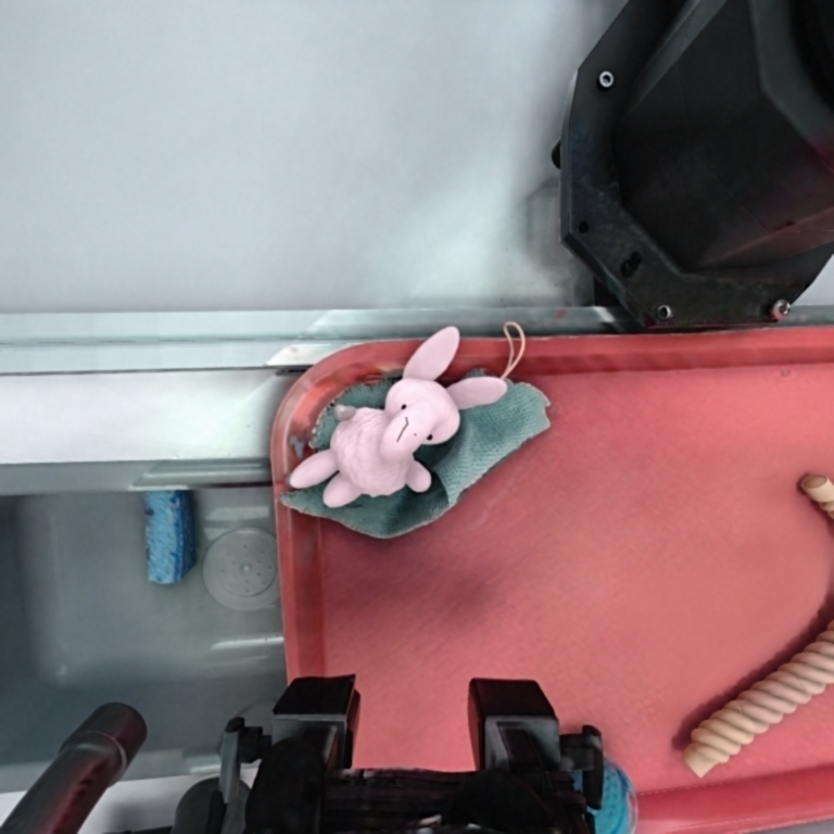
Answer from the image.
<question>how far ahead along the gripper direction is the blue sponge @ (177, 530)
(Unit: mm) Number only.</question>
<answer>75</answer>
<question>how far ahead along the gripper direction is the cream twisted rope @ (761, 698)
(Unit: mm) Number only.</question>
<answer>65</answer>
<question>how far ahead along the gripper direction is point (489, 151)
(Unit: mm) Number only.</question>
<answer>29</answer>
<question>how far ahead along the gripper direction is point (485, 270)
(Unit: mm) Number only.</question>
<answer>41</answer>
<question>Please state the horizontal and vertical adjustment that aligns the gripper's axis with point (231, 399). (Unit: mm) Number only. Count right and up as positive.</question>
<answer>-100, +134</answer>
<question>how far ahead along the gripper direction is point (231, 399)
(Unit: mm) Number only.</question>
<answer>25</answer>
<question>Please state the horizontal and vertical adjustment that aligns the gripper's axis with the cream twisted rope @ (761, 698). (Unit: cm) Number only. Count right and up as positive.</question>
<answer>+20.8, -4.2</answer>
